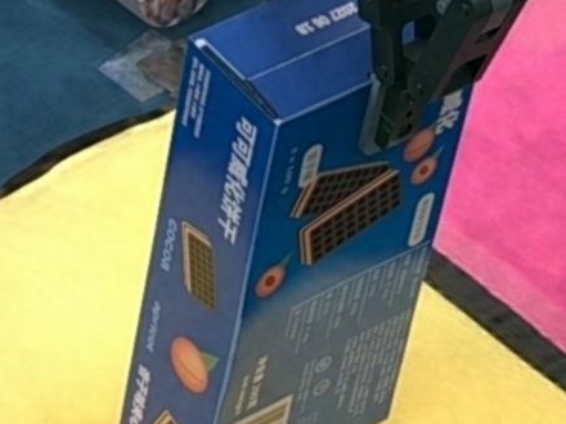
(1) Give the depth of the surface at x=179, y=132 relative to the camera.
Solution: 1.32 m
(2) Need the farther of the surface at x=472, y=337 and the surface at x=292, y=159 from the camera.
Solution: The surface at x=472, y=337
(3) Let me know the depth of the blue box at pixel x=252, y=309.
Solution: 1.34 m
(4) i need the depth for the surface at x=336, y=330
Solution: 1.40 m
(5) What's the z-distance of the surface at x=14, y=306 from the camera?
Solution: 1.51 m
